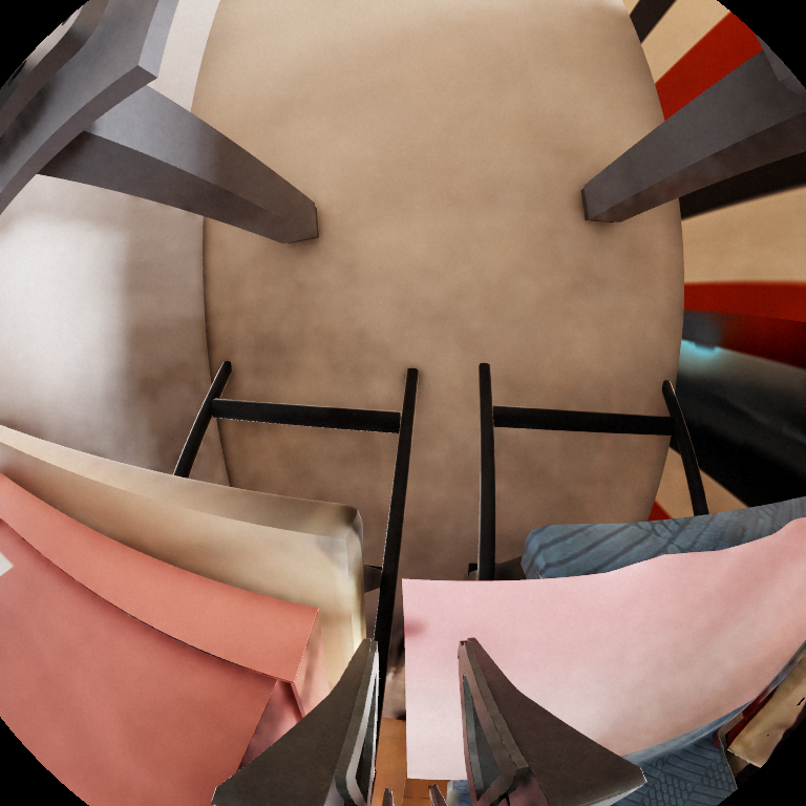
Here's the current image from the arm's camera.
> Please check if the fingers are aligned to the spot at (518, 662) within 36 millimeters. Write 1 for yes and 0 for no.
0
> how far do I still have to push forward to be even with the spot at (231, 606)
around 7 millimeters
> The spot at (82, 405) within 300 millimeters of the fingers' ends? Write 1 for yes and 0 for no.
0
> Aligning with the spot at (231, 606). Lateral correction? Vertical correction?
left 72 millimeters, then up 7 millimeters
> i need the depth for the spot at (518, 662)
around 117 millimeters
